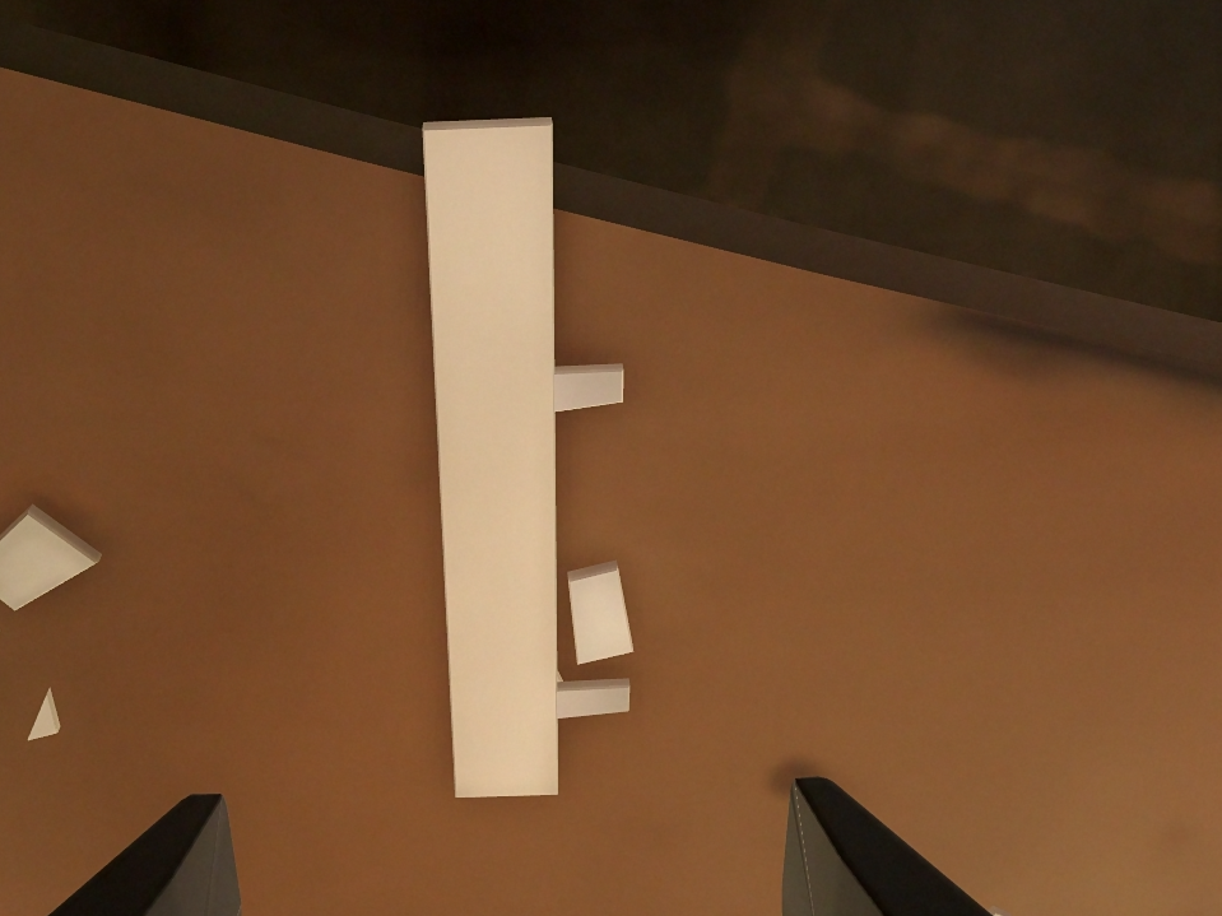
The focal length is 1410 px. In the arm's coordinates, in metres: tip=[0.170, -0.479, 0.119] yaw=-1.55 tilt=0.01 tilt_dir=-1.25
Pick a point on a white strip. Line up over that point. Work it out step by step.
White strip: at (484, 384)
Going straight down, the gripper lands at: (505, 535)
Gap right in the picture ≈ -0.002 m
Gap up in the picture ≈ 0.019 m
Picture right, in the arm's axes = (cos(yaw), sin(yaw)) = (cos(-1.55), sin(-1.55)) = (0.021, -1.000)
Picture up, in the arm's axes = (-sin(yaw), cos(yaw)) = (1.000, 0.021)
Move = gap right × picture right + gap up × picture up = -0.002 × (0.021, -1.000) + 0.019 × (1.000, 0.021) = (0.019, 0.002) m
New position = tip + move = (0.170, -0.479) + (0.019, 0.002) = (0.189, -0.477) m
Distance to move = √(0.019² + 0.002²) = 0.019 m
Lined up before the move (within 0.02 m)? 0.019 < 0.02, so yes
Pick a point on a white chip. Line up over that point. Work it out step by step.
White chip: at (43, 542)
Going straight down, the gripper lands at: (505, 535)
Gap right in the picture ≈ -0.052 m
Gap up in the picture ≈ 0.000 m
Picture right, in the arm's axes = (cos(yaw), sin(yaw)) = (cos(-1.55), sin(-1.55)) = (0.021, -1.000)
Picture up, in the arm's axes = (-sin(yaw), cos(yaw)) = (1.000, 0.021)
Move = gap right × picture right + gap up × picture up = -0.052 × (0.021, -1.000) + 0.000 × (1.000, 0.021) = (-0.001, 0.052) m
New position = tip + move = (0.170, -0.479) + (-0.001, 0.052) = (0.169, -0.427) m
Distance to move = √((-0.001)² + 0.052²) = 0.052 m
Lined up before the move (within 0.02 m)? 0.052 ≥ 0.02, so no
